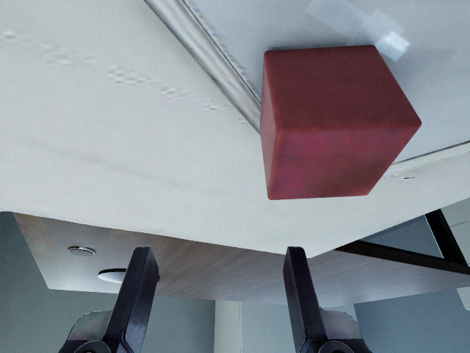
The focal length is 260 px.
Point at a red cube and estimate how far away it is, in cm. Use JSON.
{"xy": [365, 120], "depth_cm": 8.8}
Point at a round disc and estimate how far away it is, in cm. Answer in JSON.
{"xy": [87, 251], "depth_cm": 47.9}
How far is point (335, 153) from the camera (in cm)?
9.8
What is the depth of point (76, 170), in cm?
22.0
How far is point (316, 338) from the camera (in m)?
0.085
